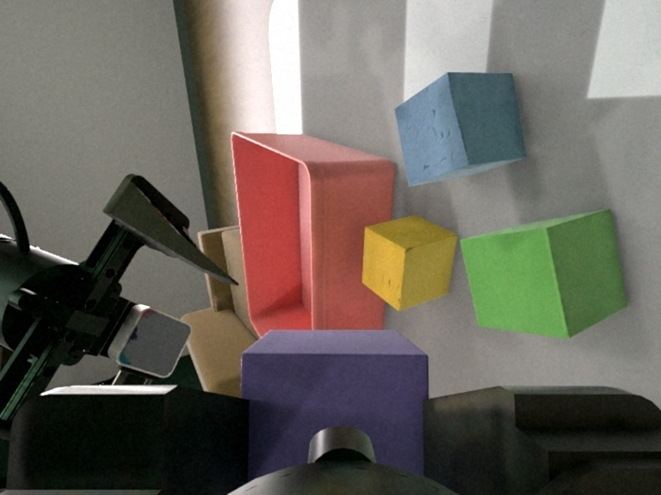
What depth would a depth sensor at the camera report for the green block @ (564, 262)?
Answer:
19.8 cm.
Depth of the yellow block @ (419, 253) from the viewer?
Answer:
31.1 cm.
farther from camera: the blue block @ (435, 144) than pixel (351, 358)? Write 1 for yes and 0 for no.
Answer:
1
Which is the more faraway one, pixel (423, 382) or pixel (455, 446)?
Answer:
Pixel (423, 382).
